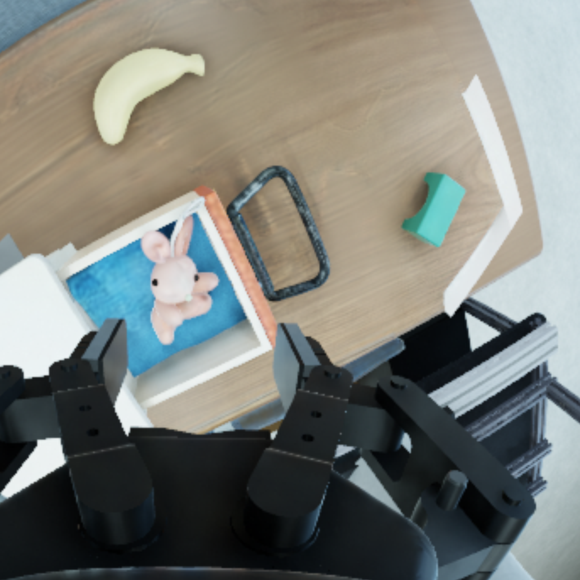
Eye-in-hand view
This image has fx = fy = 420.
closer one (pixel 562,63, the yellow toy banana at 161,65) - the yellow toy banana at 161,65
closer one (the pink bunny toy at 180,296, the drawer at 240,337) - the pink bunny toy
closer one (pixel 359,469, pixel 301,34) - pixel 301,34
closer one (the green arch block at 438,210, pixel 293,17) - pixel 293,17
